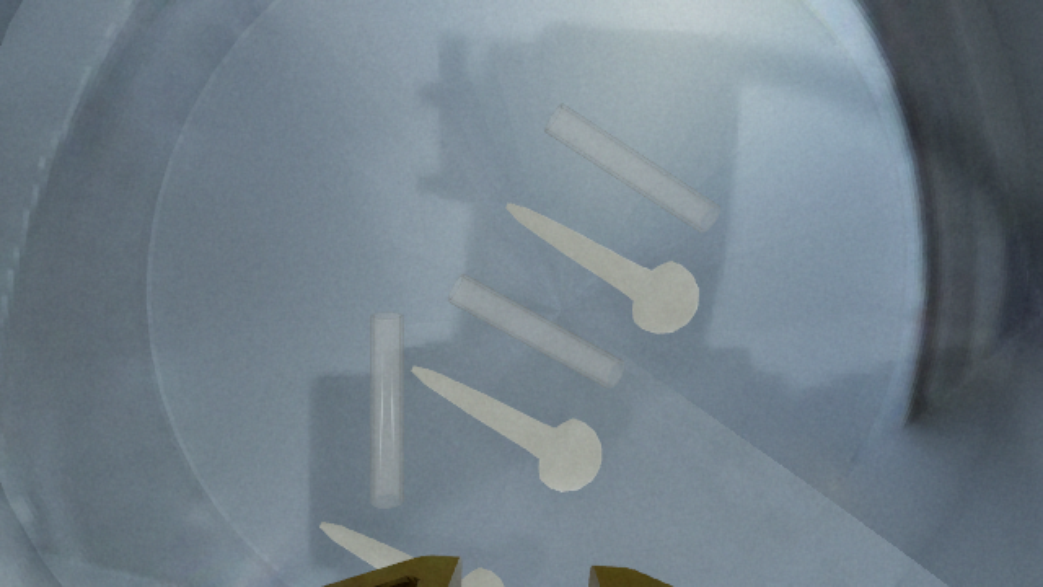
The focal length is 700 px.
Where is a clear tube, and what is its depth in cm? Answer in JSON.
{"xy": [393, 395], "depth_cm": 14.4}
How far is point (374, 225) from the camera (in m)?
0.143
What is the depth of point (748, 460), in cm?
17.2
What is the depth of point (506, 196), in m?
0.147
